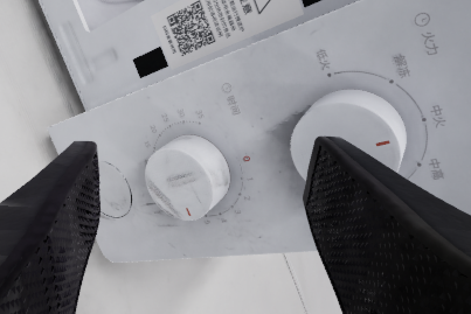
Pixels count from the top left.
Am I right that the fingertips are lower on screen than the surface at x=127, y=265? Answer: no
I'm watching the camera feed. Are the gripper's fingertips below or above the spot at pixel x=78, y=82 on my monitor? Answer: below
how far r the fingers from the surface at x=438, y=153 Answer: approx. 9.0 centimetres
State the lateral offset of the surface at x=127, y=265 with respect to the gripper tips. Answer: left: 4.3 centimetres
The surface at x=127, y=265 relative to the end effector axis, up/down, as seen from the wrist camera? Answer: down: 16.8 centimetres
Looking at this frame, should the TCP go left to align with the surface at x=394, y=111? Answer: no
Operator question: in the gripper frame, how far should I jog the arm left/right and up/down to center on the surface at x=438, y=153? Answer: right: 8.4 centimetres, down: 1.3 centimetres
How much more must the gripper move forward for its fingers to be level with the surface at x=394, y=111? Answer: approx. 3.7 centimetres
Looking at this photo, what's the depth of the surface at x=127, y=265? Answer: approx. 29.8 centimetres
